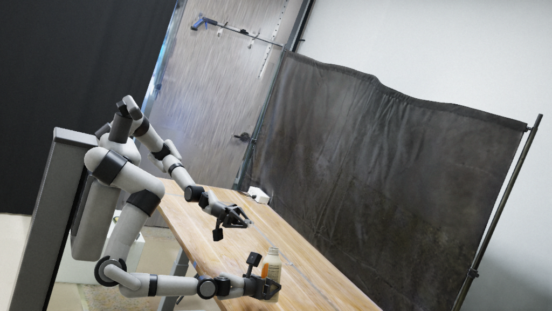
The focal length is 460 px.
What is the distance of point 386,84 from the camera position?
307.9 centimetres

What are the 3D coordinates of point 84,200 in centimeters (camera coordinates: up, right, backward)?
(-14.3, -61.6, -146.8)

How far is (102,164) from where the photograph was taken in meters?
1.33

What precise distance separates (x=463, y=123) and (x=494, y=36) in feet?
3.26

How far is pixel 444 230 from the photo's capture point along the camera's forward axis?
5.784 feet

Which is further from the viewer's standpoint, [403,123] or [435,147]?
[403,123]

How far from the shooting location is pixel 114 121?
1.47 m

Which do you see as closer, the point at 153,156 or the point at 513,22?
the point at 153,156

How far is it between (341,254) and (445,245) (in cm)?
53.0

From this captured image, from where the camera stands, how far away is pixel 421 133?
75.46 inches

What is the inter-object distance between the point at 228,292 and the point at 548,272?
1.53m

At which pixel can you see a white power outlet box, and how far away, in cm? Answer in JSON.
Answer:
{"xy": [264, 198], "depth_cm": 264.6}

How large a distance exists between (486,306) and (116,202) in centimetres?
184.6

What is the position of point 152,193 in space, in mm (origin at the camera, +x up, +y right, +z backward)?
(-115, -374, -1377)

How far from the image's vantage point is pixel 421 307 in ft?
5.84

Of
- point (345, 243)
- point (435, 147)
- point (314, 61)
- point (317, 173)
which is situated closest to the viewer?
point (435, 147)

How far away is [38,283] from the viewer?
1505mm

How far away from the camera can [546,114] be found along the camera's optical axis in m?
2.20
